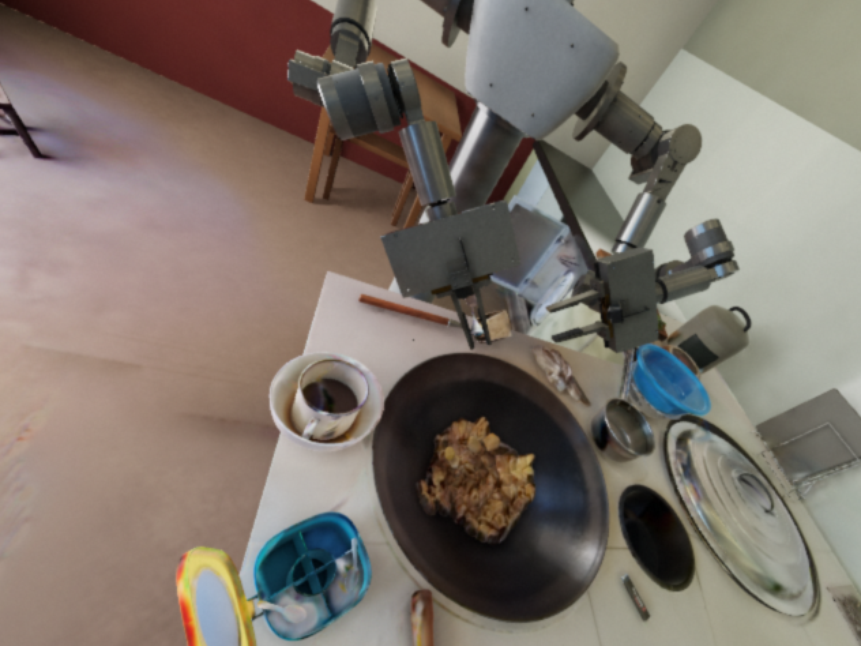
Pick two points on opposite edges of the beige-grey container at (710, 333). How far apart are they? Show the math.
Actual size: about 21.2 cm
Endpoints: (696, 314), (729, 358)
Size in the image = sqrt((729 - 696)^2 + (358 - 314)^2) = 55 px
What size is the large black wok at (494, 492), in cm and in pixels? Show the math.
Actual size: about 56.6 cm
Endpoints: (411, 368), (570, 606)
Size in the image = sqrt((570 - 411)^2 + (606 - 368)^2) = 286 px
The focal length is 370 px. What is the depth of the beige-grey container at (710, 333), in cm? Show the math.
Depth = focal length * actual size / size in the image = 370 * 21.2 / 55 = 142.6 cm
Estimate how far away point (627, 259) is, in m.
0.59
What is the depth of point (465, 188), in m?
0.99
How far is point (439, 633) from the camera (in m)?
0.55
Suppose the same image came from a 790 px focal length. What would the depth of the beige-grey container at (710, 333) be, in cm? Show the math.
Depth = focal length * actual size / size in the image = 790 * 21.2 / 55 = 304.5 cm
